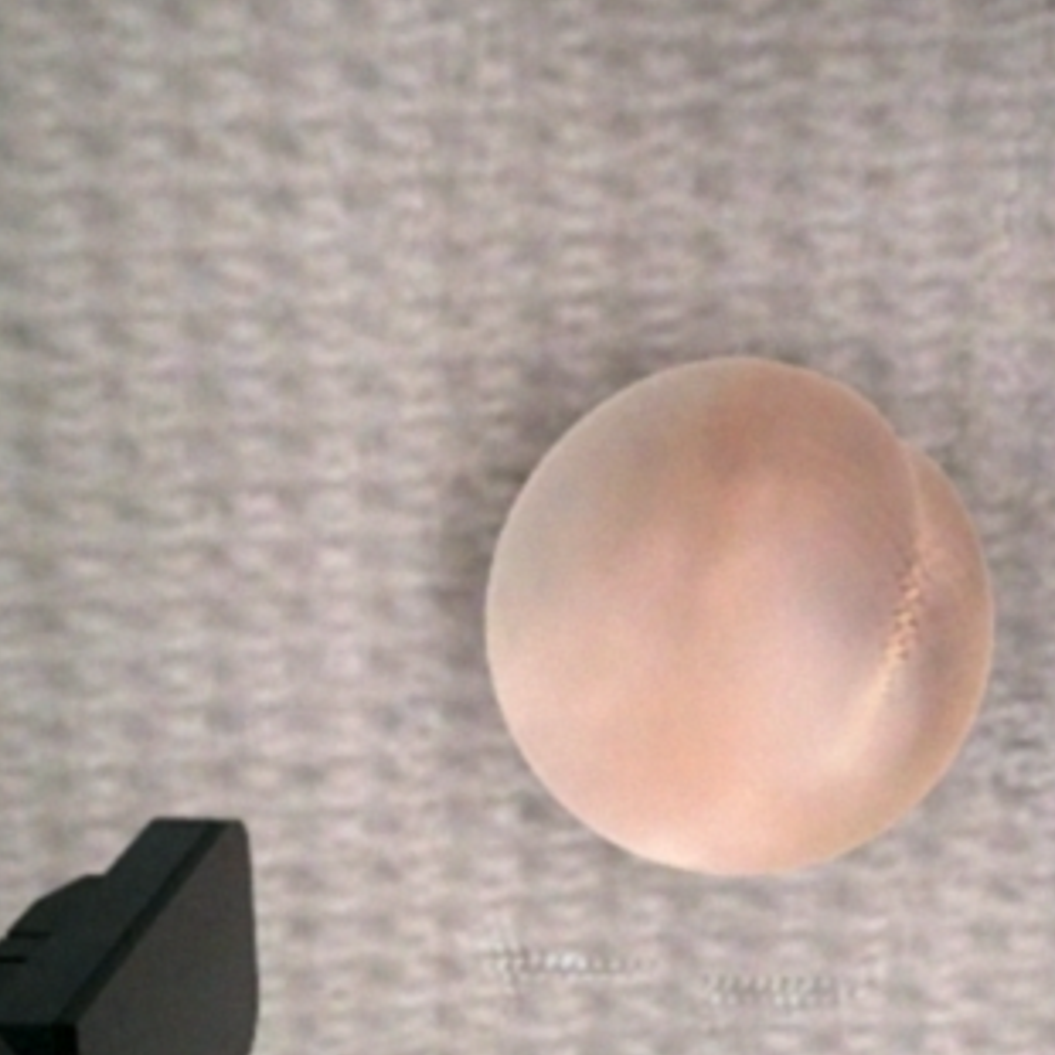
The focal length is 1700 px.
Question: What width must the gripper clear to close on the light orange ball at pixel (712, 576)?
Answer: It measures about 5.9 cm.

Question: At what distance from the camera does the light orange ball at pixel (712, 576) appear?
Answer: Somewhere near 18.2 cm.

